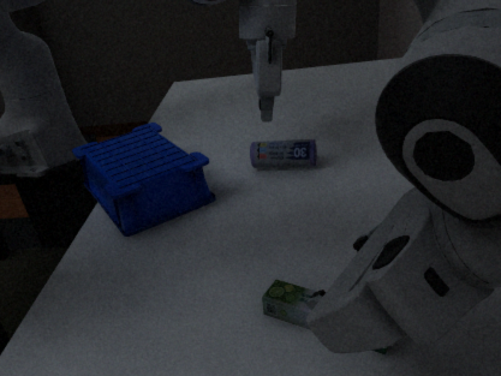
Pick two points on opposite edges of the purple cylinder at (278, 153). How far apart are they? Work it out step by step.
True size ≈ 11.4 cm
Opposite edges: (250, 154), (316, 152)
Size in pixels = √((316 − 250)² + (154 − 152)²) = 66 px
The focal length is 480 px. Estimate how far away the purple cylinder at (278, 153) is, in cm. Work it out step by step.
Distance from the camera = focal length × true size / size in pixels = 480 × 11.4 / 66 = 82.9 cm
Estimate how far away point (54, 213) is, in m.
1.020
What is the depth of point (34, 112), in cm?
91.0
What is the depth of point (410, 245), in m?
0.330
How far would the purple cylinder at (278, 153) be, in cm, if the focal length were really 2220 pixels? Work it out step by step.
Distance from the camera = focal length × true size / size in pixels = 2220 × 11.4 / 66 = 383.5 cm
